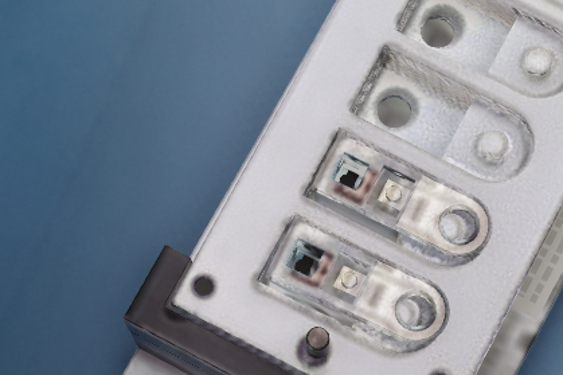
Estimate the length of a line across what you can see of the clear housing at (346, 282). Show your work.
True span ~ 4.6 cm
Edge pixels: (278, 249), (443, 330)
Apparent span = sqrt((443 - 278)**2 + (330 - 249)**2) = 184 px
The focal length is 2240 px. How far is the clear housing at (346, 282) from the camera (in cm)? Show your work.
Depth = focal length * true span / apparent span = 2240 * 4.6 / 184 = 56.0 cm
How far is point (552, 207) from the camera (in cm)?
57.0
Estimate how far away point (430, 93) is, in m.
0.593
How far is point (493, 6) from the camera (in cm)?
58.8
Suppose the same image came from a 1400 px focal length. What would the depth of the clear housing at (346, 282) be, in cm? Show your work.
Depth = focal length * true span / apparent span = 1400 * 4.6 / 184 = 35.0 cm
